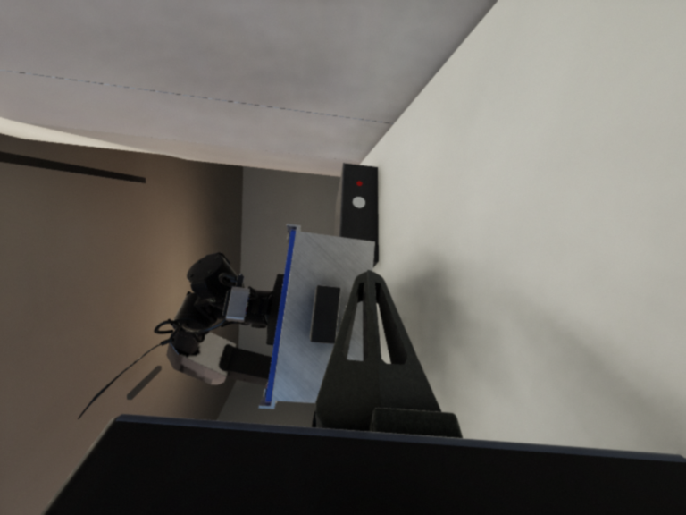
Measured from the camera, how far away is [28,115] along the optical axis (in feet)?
2.232

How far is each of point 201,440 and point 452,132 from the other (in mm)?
271

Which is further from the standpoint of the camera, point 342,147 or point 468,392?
point 342,147

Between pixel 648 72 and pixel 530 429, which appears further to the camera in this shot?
pixel 530 429

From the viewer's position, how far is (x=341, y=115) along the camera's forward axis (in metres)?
0.456

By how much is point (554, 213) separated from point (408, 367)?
0.371 feet

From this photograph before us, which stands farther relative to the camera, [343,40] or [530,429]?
[343,40]

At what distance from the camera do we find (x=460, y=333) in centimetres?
19.6

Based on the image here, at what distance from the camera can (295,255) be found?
19.5 cm

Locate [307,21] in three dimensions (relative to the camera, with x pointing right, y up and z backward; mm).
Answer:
(-33, 221, -238)

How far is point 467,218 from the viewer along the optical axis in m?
0.199

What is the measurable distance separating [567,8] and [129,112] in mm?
751

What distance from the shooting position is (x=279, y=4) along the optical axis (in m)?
0.221

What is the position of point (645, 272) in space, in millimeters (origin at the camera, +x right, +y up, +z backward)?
(106, -5, -89)

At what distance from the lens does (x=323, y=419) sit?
6.0 cm

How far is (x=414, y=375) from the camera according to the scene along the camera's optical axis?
0.235 feet

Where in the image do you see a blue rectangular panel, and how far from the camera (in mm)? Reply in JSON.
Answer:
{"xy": [284, 284], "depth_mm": 190}

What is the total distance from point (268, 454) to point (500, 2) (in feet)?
0.928
